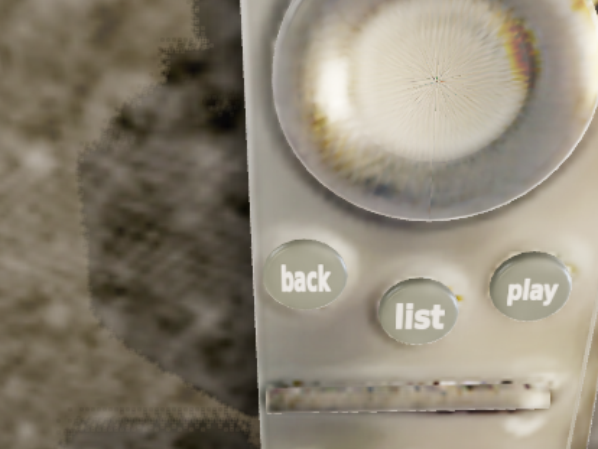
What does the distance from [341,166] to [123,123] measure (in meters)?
0.026

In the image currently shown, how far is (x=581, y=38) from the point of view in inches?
2.90

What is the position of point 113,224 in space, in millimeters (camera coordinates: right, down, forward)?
(-19, 0, 101)

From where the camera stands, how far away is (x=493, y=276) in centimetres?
8.6

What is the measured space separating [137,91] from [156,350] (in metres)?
0.032

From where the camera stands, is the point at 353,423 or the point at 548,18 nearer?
the point at 548,18

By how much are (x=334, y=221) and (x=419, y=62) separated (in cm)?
1.6

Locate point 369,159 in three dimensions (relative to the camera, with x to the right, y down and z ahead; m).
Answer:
(0.006, -0.005, 0.081)

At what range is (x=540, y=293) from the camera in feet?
0.284

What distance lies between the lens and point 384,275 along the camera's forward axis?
87mm

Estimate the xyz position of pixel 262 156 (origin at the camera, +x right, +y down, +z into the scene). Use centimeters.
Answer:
(-0.3, -0.6, 8.1)

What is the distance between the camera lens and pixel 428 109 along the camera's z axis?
78 millimetres

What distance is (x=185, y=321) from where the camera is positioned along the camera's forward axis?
0.108 meters

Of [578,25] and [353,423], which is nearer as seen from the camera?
[578,25]

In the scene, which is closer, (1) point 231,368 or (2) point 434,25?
(2) point 434,25

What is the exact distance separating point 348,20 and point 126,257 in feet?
0.136

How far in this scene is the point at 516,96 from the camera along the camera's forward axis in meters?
0.077

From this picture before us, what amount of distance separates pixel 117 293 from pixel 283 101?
0.126ft

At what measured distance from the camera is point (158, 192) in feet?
0.324

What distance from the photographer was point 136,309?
0.351 ft
